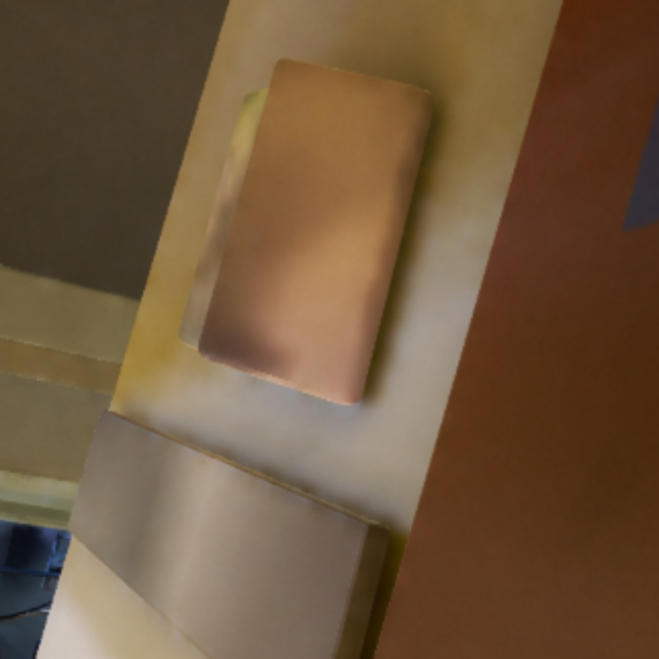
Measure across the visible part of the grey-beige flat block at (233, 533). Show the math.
Actual span ≈ 3.2 cm
Opposite edges: (189, 640), (259, 472)
Span in pixels = √((259 - 189)² + (640 - 472)²) = 182 px
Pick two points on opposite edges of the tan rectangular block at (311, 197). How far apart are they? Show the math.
Actual span ≈ 5.1 cm
Opposite edges: (266, 380), (343, 70)
Span in pixels = √((343 - 266)² + (380 - 70)²) = 319 px
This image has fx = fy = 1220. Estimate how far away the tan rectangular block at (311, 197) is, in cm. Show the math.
Distance = focal length × actual span / span in pixels = 1220 × 5.1 / 319 = 19.5 cm
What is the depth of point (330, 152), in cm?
19.4
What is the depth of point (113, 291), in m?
0.33
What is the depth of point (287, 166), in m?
0.20
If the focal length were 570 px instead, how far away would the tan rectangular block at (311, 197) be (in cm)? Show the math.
Distance = focal length × actual span / span in pixels = 570 × 5.1 / 319 = 9.1 cm
